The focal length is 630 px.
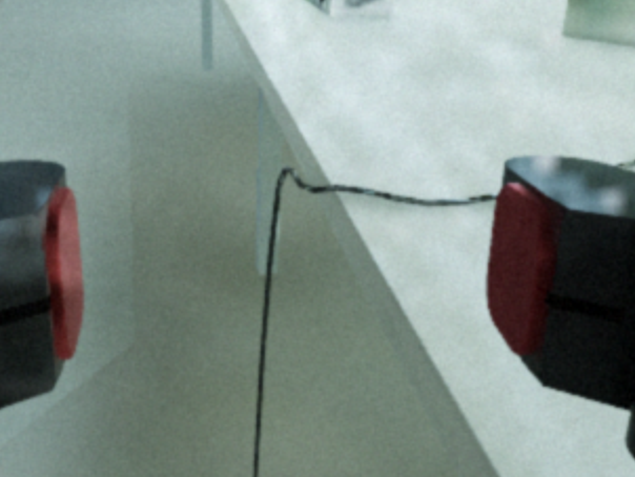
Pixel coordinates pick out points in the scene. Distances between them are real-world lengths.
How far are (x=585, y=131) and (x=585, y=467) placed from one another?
357mm

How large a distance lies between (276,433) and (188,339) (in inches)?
12.62

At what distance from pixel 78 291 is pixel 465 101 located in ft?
1.64

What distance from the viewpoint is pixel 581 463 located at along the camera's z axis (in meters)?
0.24

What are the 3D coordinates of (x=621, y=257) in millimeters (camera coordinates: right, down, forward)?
(54, 3, 124)

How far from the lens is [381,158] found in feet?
1.53

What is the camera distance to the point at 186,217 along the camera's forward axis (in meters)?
1.86

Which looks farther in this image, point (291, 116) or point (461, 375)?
point (291, 116)

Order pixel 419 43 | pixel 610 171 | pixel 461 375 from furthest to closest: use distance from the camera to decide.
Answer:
1. pixel 419 43
2. pixel 461 375
3. pixel 610 171

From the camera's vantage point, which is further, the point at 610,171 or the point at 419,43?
the point at 419,43

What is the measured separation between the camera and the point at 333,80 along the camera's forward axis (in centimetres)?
62.5

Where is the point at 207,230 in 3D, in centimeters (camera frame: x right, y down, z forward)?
(-32.1, -2.5, 180.3)

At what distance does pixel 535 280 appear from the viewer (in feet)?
0.44

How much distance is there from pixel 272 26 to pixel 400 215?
0.52m

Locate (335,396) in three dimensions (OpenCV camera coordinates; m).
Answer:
(0.030, 0.310, 1.291)

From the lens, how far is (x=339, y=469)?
1.14 metres

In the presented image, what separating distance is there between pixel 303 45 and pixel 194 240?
108.5 centimetres

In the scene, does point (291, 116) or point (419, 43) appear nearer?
point (291, 116)

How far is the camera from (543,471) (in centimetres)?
24.0

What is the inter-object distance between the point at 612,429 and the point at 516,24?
73.2 cm

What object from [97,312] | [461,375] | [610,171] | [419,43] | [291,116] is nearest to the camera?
[610,171]

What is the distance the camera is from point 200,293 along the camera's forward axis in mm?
1544

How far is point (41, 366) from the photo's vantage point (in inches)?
4.77
